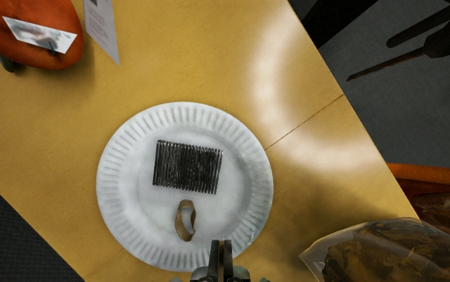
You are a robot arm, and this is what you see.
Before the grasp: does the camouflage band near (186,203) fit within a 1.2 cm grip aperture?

no

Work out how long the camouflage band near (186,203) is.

about 5.3 cm

